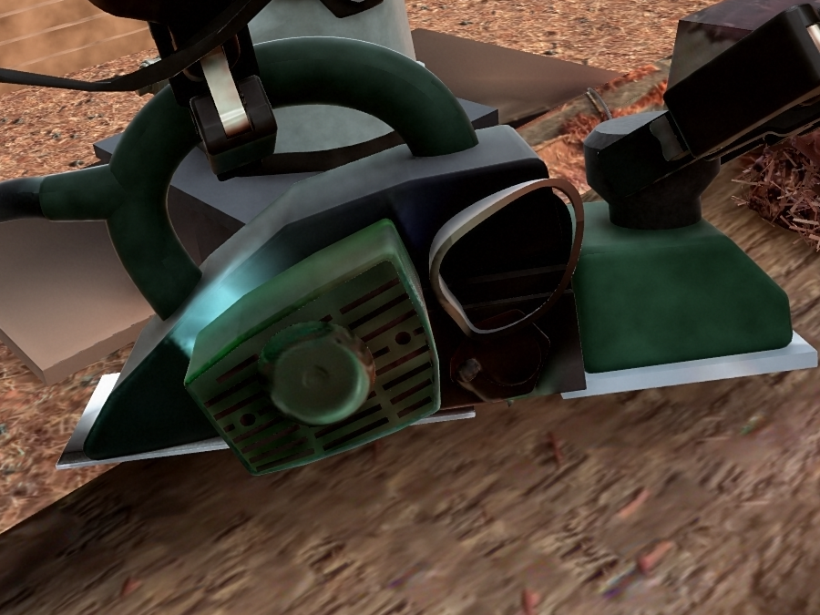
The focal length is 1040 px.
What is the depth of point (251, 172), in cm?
73.7
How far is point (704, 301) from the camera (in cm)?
42.5
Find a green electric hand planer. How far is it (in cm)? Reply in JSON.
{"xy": [342, 278], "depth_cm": 37.4}
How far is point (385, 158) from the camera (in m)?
0.471
